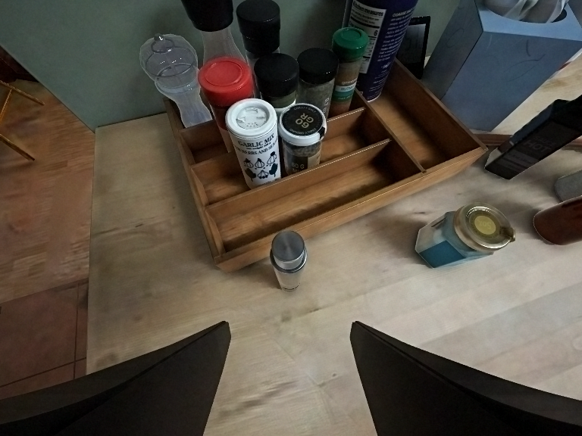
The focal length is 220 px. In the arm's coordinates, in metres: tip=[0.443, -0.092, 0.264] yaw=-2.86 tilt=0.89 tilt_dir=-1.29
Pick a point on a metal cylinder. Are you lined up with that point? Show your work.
Metal cylinder: pixel (283, 254)
Where the gripper would land if lowered straight down: (290, 320)
Offset right in the image ≈ -0.005 m
Offset up in the image ≈ 0.038 m
Image right, in the arm's axes = (cos(yaw), sin(yaw)) = (cos(-2.86), sin(-2.86)) = (-0.961, -0.278)
Image up, in the arm's axes = (-sin(yaw), cos(yaw)) = (0.278, -0.961)
Move = offset right * image right + offset up * image up = -0.005 * (-0.961, -0.278) + 0.038 * (0.278, -0.961) = (0.015, -0.035) m
Target = tip + move = (0.443, -0.092) + (0.015, -0.035) = (0.458, -0.127) m
Length of the move = sqrt(0.015^2 + (-0.035)^2) = 0.038 m
Lined up (within 0.02 m)? 0.038 >= 0.02, so no
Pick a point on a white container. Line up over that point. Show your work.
White container: pixel (254, 151)
Where the gripper would land if lowered straight down: (290, 320)
Offset right in the image ≈ -0.038 m
Offset up in the image ≈ 0.160 m
Image right, in the arm's axes = (cos(yaw), sin(yaw)) = (cos(-2.86), sin(-2.86)) = (-0.961, -0.278)
Image up, in the arm's axes = (-sin(yaw), cos(yaw)) = (0.278, -0.961)
Move = offset right * image right + offset up * image up = -0.038 * (-0.961, -0.278) + 0.160 * (0.278, -0.961) = (0.081, -0.143) m
Target = tip + move = (0.443, -0.092) + (0.081, -0.143) = (0.524, -0.235) m
Length of the move = sqrt(0.081^2 + (-0.143)^2) = 0.164 m
Lined up before moving (within 0.02 m)? 0.164 >= 0.02, so no
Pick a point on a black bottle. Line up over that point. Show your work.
Black bottle: pixel (564, 116)
Where the gripper would land if lowered straight down: (290, 320)
Offset right in the image ≈ 0.296 m
Offset up in the image ≈ 0.204 m
Image right, in the arm's axes = (cos(yaw), sin(yaw)) = (cos(-2.86), sin(-2.86)) = (-0.961, -0.278)
Image up, in the arm's axes = (-sin(yaw), cos(yaw)) = (0.278, -0.961)
Move = offset right * image right + offset up * image up = 0.296 * (-0.961, -0.278) + 0.204 * (0.278, -0.961) = (-0.228, -0.278) m
Target = tip + move = (0.443, -0.092) + (-0.228, -0.278) = (0.215, -0.370) m
Length of the move = sqrt((-0.228)^2 + (-0.278)^2) = 0.360 m
Lined up before moving (within 0.02 m)? 0.360 >= 0.02, so no
